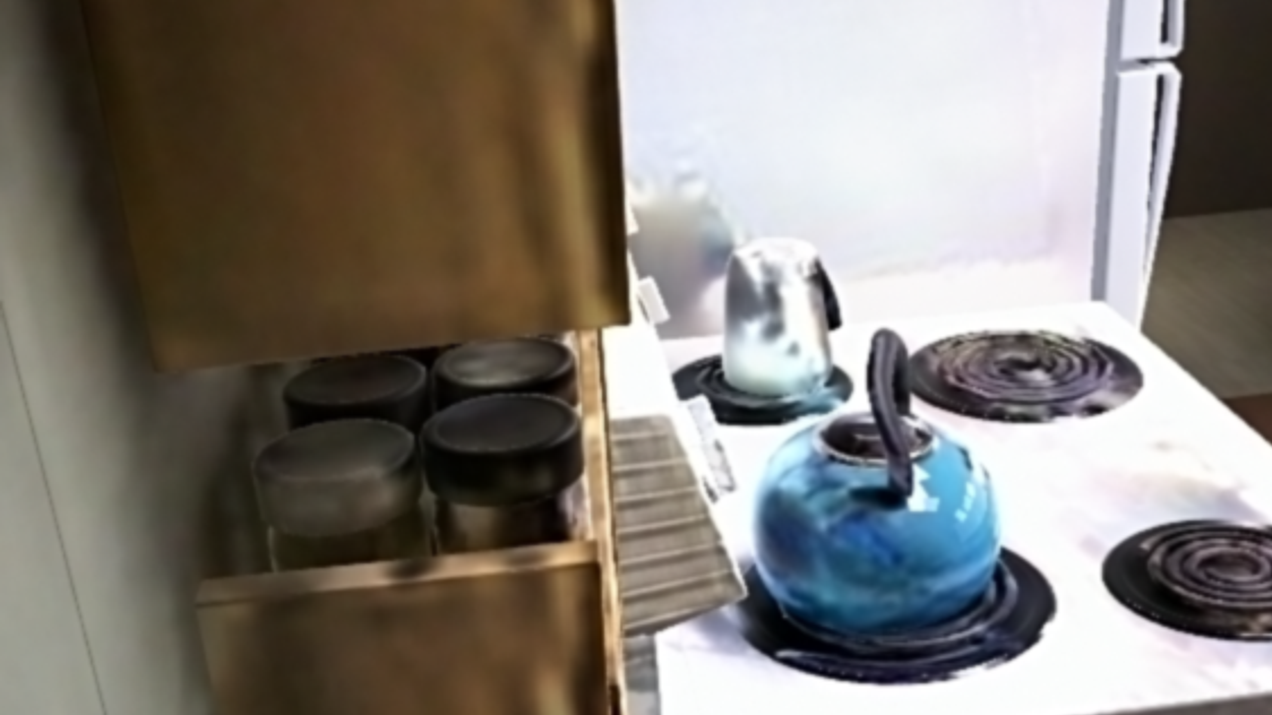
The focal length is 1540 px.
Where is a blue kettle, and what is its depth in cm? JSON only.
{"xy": [809, 517], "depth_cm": 107.1}
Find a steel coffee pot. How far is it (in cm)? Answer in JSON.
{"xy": [800, 313], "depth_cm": 146.6}
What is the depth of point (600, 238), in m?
0.330
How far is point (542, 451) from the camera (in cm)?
37.3
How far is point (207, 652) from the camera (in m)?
0.355
